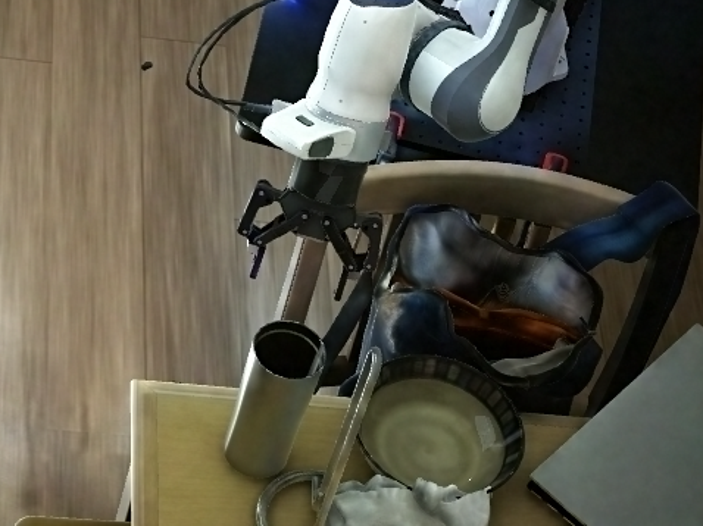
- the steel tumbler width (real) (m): 0.08
